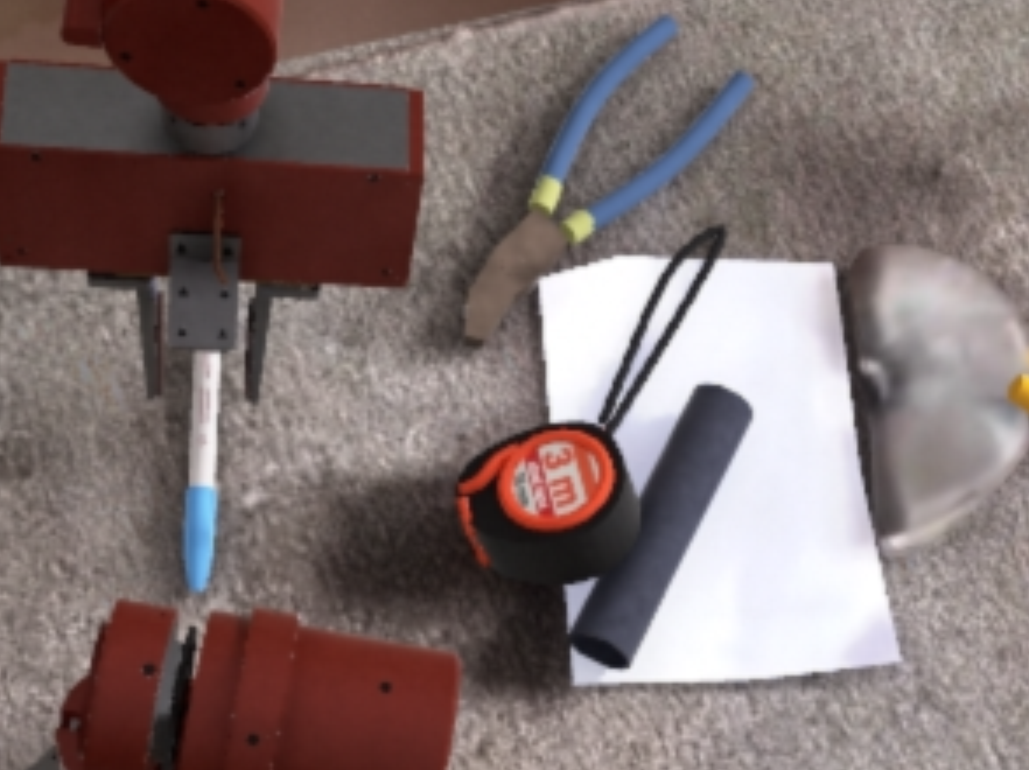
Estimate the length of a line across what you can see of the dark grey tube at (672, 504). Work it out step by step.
Physical size ~ 14.2 cm
Opposite edges: (594, 661), (730, 388)
Apparent size = sqrt((730 - 594)**2 + (661 - 388)**2) = 305 px
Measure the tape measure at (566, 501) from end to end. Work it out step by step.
Physical size ~ 7.7 cm
Opposite edges: (467, 535), (632, 480)
Apparent size = sqrt((632 - 467)**2 + (535 - 480)**2) = 174 px
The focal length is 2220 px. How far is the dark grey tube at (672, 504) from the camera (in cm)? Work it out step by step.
Distance = focal length * physical size / apparent size = 2220 * 14.2 / 305 = 103.4 cm
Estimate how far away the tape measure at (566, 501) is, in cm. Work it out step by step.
Distance = focal length * physical size / apparent size = 2220 * 7.7 / 174 = 98.2 cm
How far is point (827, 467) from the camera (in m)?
1.053
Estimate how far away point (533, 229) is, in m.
1.059
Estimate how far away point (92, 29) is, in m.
0.670
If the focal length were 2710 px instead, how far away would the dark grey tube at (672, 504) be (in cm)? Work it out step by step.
Distance = focal length * physical size / apparent size = 2710 * 14.2 / 305 = 126.2 cm
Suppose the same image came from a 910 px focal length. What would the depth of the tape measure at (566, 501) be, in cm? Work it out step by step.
Distance = focal length * physical size / apparent size = 910 * 7.7 / 174 = 40.3 cm
